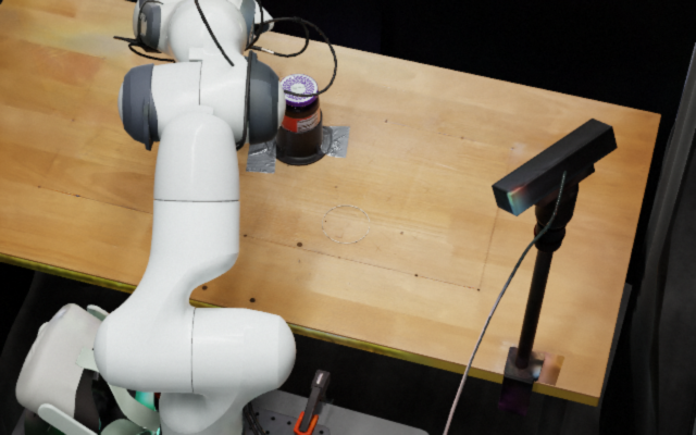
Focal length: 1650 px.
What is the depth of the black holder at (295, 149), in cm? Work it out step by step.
Physical span ≈ 8.1 cm
Edge pixels: (276, 145), (322, 135)
Span in the image = √((322 - 276)² + (145 - 135)²) = 47 px
Depth = focal length · physical span / span in the image = 1650 · 8.1 / 47 = 284.4 cm
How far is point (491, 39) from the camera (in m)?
3.213
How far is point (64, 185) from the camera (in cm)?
275.3
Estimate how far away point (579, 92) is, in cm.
326.4
